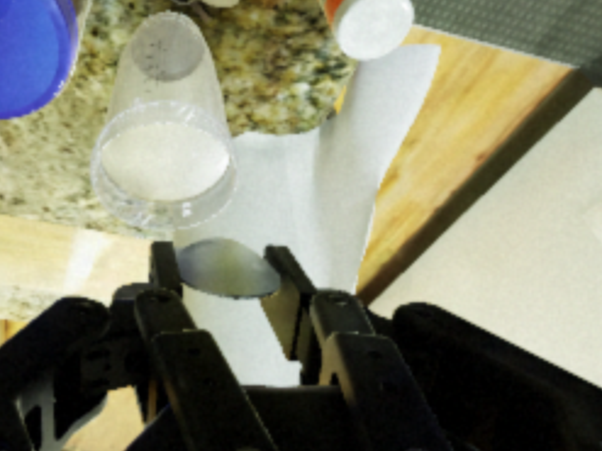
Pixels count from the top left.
How far is the white bottle near (369,18) from where the picture was taken? Use a full sentence. Answer: The picture puts the white bottle near (369,18) at a depth of 36.8 cm.
How far away does the spot at pixel (344,6) sit from the point where this was shot? Tell me briefly. Answer: The depth of the spot at pixel (344,6) is 36.2 cm.
Is the spot at pixel (478,330) more than 6 cm from where the picture was taken? Reply YES or NO. Answer: YES
Depth of the spot at pixel (220,408) from the viewer? Use a full sentence. Answer: The distance from the camera to the spot at pixel (220,408) comes out to 7.9 cm.
How far is the spot at pixel (478,330) to the metal spoon near (235,279)? Use a full sentence. Answer: In the real scene, the spot at pixel (478,330) and the metal spoon near (235,279) are separated by 5.7 cm, point to point.
I want to know how far the tall clear plastic container near (157,88) is from the white bottle near (369,18). Use a full sentence. Answer: Taking depth into account, the tall clear plastic container near (157,88) and the white bottle near (369,18) are 15.4 cm apart.
depth from camera for the metal spoon near (235,279)
Use a full sentence. Answer: The distance from the camera to the metal spoon near (235,279) is 13.5 cm.
Give the depth of the tall clear plastic container near (157,88) relative to the camera. Use a full sentence. Answer: Looking through the camera, the tall clear plastic container near (157,88) is about 32.0 cm away.
